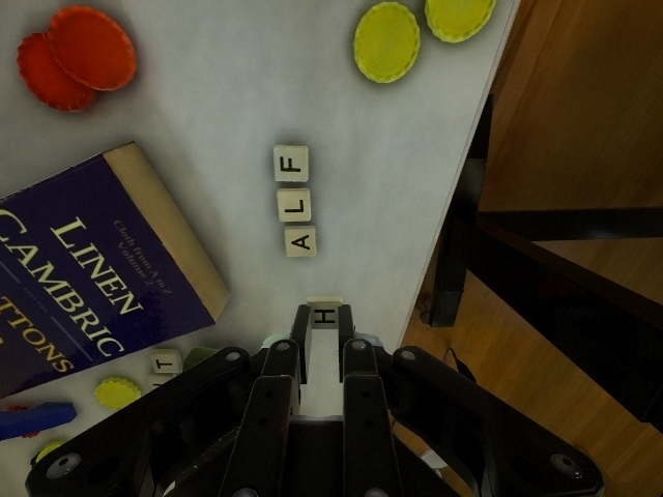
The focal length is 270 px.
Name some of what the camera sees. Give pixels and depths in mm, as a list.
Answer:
- red disc (111, 49): 127 mm
- paperback book (114, 293): 152 mm
- letter tile (301, 237): 167 mm
- yellow disc (380, 57): 133 mm

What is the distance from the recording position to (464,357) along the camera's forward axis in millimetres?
1030

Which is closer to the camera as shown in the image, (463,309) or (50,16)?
(50,16)

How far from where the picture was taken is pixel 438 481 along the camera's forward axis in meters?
0.061

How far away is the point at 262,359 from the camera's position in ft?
0.354

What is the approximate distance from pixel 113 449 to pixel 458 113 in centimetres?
19.3

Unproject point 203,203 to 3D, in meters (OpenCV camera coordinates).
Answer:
(-0.077, -0.027, 0.163)

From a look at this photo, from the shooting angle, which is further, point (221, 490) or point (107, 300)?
point (107, 300)

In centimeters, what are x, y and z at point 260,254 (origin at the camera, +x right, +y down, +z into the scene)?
(-4.7, 0.4, 17.6)

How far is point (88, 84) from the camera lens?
12.9cm

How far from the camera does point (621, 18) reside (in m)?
0.642

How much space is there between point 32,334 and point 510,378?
1363 mm

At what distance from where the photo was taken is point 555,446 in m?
0.066

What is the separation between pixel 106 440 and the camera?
0.068 m

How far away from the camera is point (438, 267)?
29.50 inches

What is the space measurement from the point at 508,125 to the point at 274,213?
81.8cm

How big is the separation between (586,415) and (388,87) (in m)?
1.703
